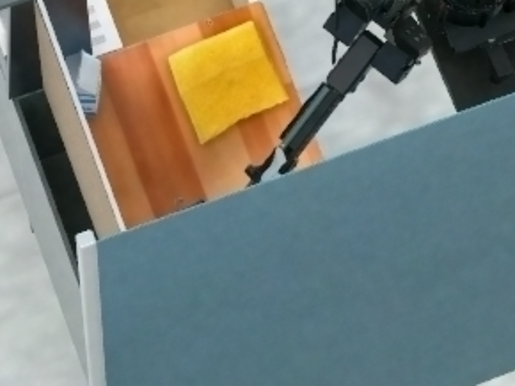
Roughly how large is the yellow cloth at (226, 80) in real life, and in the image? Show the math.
True size ≈ 11.4 cm
Opposite edges: (181, 101), (272, 60)
Size in the image = √((272 − 181)² + (101 − 60)²) = 100 px
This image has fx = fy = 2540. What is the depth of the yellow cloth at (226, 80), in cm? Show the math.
Distance = focal length × true size / size in the image = 2540 × 11.4 / 100 = 289.6 cm
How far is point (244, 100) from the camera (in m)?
2.851
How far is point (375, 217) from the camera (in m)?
2.318
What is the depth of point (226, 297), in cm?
236.8
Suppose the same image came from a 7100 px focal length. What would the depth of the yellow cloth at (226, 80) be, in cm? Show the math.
Distance = focal length × true size / size in the image = 7100 × 11.4 / 100 = 809.4 cm
